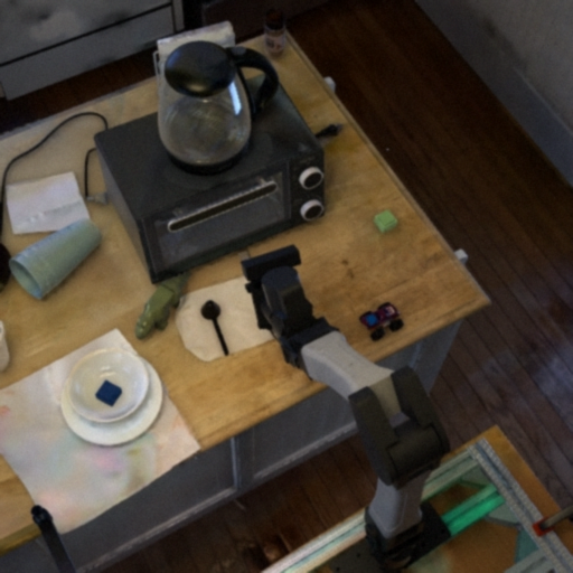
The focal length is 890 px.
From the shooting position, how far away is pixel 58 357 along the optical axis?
1.593m

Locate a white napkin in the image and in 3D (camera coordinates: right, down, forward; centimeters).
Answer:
(36, 207), at (-48.8, -15.4, 173.7)

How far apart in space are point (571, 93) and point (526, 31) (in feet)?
0.833

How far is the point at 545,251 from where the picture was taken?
280.9 centimetres

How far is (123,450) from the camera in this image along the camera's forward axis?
59.47 inches

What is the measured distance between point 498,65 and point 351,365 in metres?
2.116

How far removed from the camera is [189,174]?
1544 millimetres

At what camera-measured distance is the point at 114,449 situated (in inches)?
59.48

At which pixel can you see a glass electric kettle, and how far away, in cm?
(215,93), 139.4 cm

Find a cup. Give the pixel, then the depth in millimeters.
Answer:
[62,261], 1611 millimeters

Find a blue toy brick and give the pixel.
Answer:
[107, 388]

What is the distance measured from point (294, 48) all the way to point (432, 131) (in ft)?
3.800

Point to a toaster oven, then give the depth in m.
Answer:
(184,225), 1.505 m

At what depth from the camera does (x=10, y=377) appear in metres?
1.571

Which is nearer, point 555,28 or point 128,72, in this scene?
point 555,28

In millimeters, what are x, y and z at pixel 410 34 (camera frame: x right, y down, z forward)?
(450, -918, 3240)

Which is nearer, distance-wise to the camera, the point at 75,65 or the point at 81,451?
the point at 81,451

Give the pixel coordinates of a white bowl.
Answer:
(135,381)

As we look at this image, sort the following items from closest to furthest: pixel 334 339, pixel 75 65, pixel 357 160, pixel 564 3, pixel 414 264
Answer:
pixel 334 339, pixel 414 264, pixel 357 160, pixel 564 3, pixel 75 65

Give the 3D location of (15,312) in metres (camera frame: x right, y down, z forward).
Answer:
(-0.498, 0.048, 1.633)

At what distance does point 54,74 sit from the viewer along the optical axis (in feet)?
9.736

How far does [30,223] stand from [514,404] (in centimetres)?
149.1

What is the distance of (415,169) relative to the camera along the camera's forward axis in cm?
294.6
